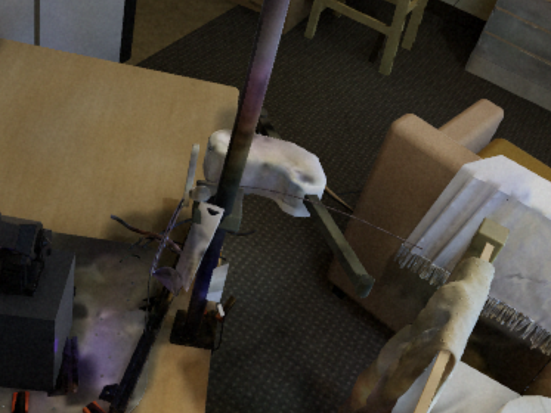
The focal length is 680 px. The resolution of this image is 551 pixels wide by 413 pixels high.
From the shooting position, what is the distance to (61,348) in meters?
1.174

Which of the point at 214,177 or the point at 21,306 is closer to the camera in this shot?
the point at 21,306

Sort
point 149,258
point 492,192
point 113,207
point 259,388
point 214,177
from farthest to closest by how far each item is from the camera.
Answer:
1. point 259,388
2. point 492,192
3. point 113,207
4. point 149,258
5. point 214,177

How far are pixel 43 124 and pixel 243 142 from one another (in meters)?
0.852

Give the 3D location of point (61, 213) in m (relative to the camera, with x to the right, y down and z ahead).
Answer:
(-0.459, 0.014, 1.476)

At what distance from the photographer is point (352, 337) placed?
2381mm

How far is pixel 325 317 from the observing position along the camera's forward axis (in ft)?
7.926

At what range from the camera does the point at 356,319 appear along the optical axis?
8.016 feet

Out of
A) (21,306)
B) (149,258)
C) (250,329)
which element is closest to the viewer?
(21,306)

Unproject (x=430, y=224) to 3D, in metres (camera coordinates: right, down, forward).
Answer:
(0.459, 0.055, 1.994)

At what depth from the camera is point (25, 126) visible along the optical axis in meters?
1.642

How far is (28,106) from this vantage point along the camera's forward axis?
1.693 metres

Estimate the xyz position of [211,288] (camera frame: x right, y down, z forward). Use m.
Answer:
(-0.107, 0.138, 1.156)

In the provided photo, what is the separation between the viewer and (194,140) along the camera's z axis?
1.749 metres

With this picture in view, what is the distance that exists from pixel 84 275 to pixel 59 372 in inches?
8.66

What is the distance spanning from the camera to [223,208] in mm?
1084

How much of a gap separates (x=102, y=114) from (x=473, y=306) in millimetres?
1040

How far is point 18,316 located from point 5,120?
762 mm

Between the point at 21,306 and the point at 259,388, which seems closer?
the point at 21,306

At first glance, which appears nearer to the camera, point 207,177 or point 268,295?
point 207,177

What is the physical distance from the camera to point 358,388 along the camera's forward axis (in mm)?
1537

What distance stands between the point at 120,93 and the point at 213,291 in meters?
0.845

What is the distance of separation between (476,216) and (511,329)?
367 mm
